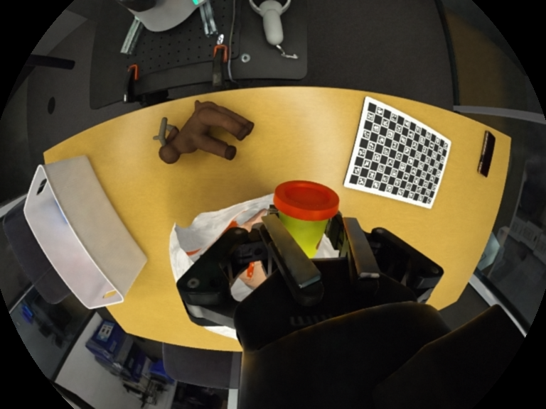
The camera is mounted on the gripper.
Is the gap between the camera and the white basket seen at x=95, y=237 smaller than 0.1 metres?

No

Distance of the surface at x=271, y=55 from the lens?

0.338 metres

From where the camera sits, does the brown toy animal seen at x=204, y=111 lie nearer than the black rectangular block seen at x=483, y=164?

Yes

